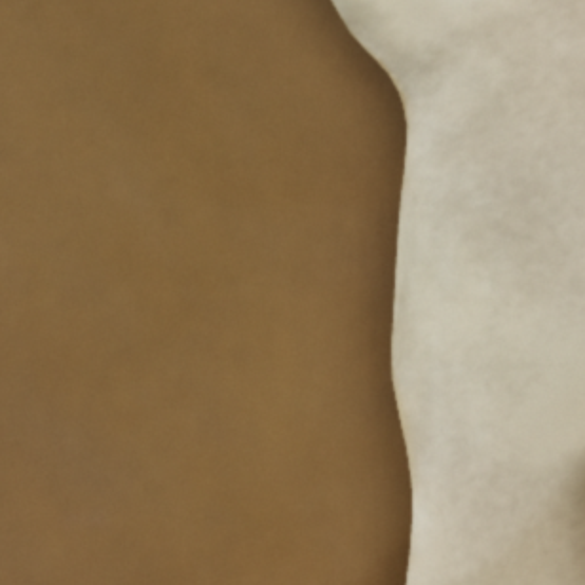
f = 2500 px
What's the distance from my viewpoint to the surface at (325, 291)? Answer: 515 mm
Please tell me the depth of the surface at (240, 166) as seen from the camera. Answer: 524 mm
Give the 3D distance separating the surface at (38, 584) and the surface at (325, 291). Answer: 85 mm
